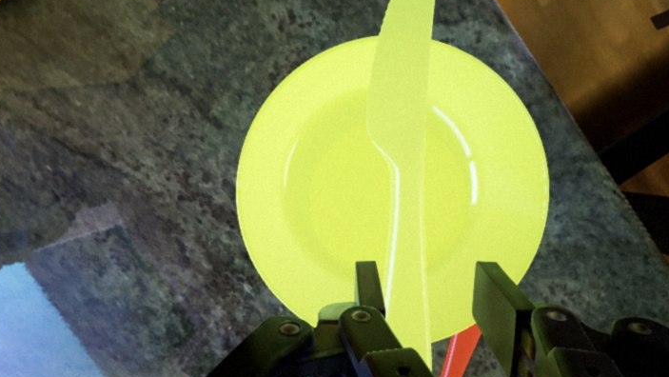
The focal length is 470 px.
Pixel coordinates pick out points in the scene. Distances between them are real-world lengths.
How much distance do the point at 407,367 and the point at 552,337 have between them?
4.1 centimetres

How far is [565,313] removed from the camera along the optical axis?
124mm

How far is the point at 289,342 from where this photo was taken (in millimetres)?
110

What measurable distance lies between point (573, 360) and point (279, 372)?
0.203 feet

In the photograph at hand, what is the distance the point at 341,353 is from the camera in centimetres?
11.6

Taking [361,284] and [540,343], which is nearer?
[540,343]

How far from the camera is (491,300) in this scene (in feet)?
0.489

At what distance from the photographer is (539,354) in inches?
4.44

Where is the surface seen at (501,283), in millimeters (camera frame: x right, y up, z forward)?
(52, -29, 147)

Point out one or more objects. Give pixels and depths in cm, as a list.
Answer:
- yellow knife [407, 255]: 17.2 cm

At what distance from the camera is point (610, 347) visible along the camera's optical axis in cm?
11.9

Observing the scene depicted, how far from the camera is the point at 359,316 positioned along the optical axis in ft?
0.396

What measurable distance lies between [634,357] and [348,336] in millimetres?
70

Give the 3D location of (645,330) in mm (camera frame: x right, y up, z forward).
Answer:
(76, -35, 115)

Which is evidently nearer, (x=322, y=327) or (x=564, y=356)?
(x=564, y=356)

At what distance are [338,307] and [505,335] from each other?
0.050 meters

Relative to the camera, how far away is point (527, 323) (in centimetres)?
13.1

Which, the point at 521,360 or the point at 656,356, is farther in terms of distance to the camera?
the point at 521,360
